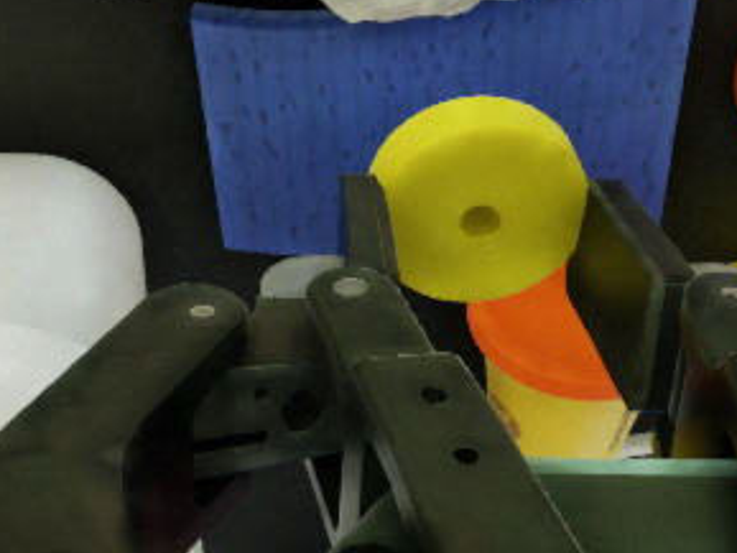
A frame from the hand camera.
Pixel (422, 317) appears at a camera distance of 27.7 centimeters.
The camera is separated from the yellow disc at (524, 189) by 16.2 centimeters.
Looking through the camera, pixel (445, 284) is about 17.3 centimeters away.
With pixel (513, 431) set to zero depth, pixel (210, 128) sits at -3.5 centimeters.
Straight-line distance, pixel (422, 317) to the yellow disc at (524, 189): 11.9 centimeters.
